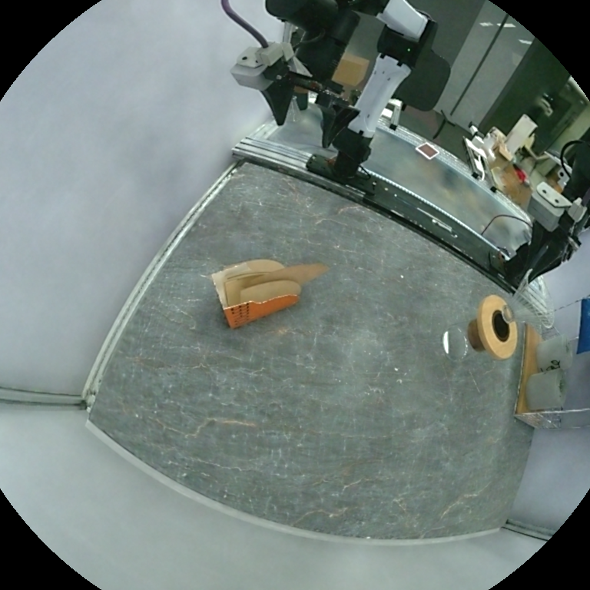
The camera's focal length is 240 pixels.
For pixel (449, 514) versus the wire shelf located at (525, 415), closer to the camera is pixel (449, 514).
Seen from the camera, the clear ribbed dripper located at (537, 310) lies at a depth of 25.9 centimeters.
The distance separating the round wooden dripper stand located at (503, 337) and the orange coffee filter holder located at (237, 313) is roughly 46.3 centimeters.
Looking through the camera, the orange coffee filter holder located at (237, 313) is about 33.7 centimeters away.
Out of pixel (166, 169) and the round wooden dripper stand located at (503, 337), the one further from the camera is pixel (166, 169).
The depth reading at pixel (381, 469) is 34.7 centimeters.
